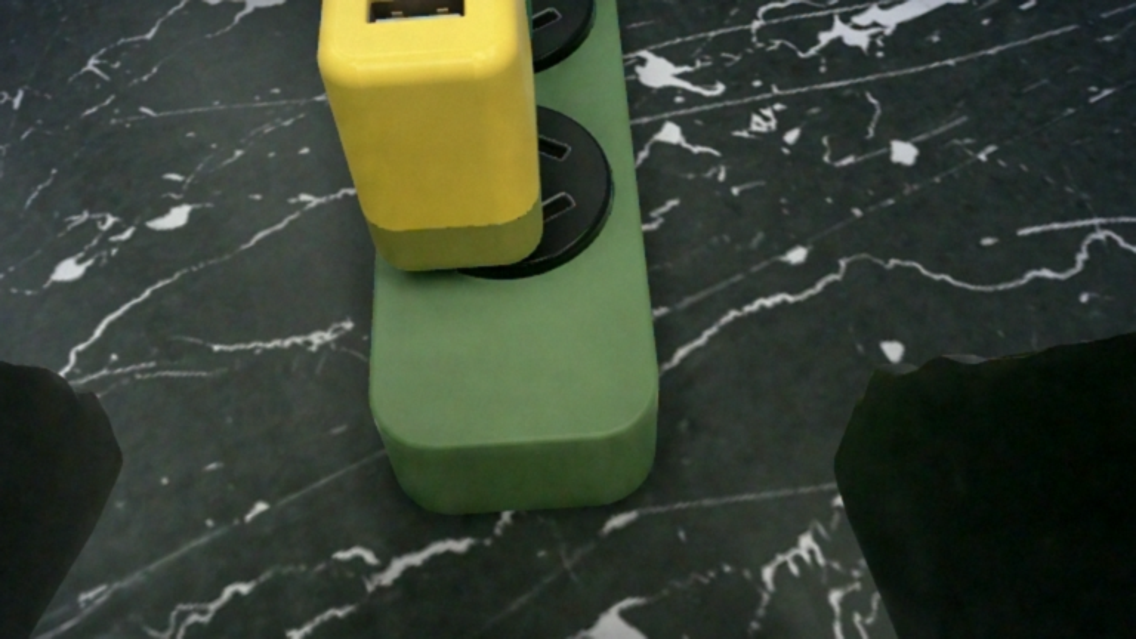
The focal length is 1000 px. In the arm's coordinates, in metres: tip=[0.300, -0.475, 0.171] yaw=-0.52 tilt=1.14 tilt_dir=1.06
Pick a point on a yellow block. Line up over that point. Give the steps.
Yellow block: pixel (462, 176)
Going straight down, the gripper lands at: (540, 590)
Error right in the picture: about -0.008 m
Error up in the picture: about 0.043 m
Picture right, in the arm's axes = (cos(yaw), sin(yaw)) = (cos(-0.52), sin(-0.52)) = (0.868, -0.497)
Picture up, in the arm's axes = (-sin(yaw), cos(yaw)) = (0.497, 0.868)
Move = error right * picture right + error up * picture up = -0.008 * (0.868, -0.497) + 0.043 * (0.497, 0.868) = (0.014, 0.041) m
Target = tip + move = (0.300, -0.475) + (0.014, 0.041) = (0.314, -0.434) m
Distance to move = sqrt(0.014^2 + 0.041^2) = 0.043 m
Lined up already (within 0.02 m)? 0.043 >= 0.02, so no
